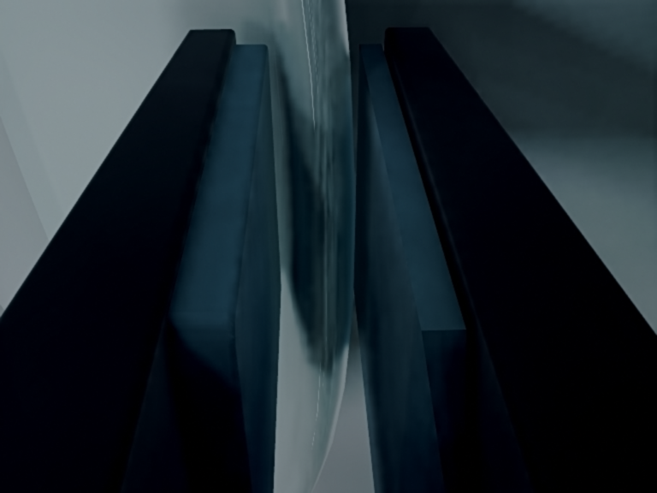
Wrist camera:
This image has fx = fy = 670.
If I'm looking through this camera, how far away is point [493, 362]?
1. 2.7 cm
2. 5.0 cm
1.
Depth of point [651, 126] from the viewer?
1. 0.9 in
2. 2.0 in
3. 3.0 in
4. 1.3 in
3.
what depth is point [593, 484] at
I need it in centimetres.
2.2 cm
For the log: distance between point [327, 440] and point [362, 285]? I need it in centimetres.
2.1 cm
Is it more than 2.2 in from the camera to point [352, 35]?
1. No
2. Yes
2.
